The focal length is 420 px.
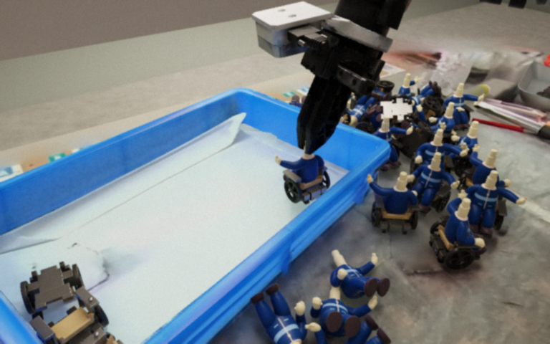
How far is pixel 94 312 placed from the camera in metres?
0.307

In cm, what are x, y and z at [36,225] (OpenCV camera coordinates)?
(-22.8, 5.1, 40.6)

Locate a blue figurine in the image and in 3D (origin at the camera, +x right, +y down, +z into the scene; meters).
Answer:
(346, 283), at (0.058, 0.090, 0.342)

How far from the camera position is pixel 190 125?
1.692 feet

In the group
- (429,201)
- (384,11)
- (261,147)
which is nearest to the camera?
(384,11)

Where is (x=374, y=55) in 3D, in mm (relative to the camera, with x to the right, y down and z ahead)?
(84, -98, 358)

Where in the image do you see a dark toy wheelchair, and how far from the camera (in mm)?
(45,293), 315 mm

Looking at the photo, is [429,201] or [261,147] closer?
[429,201]

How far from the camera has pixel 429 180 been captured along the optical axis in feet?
1.409

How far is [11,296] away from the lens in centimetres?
34.4

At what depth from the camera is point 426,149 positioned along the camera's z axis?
472mm

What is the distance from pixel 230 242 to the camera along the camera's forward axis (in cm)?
39.8

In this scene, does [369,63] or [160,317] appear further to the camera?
[369,63]

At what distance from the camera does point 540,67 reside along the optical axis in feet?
2.437

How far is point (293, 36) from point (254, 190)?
0.657ft

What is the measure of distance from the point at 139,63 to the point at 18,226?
1.453ft

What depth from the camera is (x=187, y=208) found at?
0.437 meters

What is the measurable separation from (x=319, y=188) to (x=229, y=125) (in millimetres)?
171

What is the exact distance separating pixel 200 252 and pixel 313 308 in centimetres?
12.1
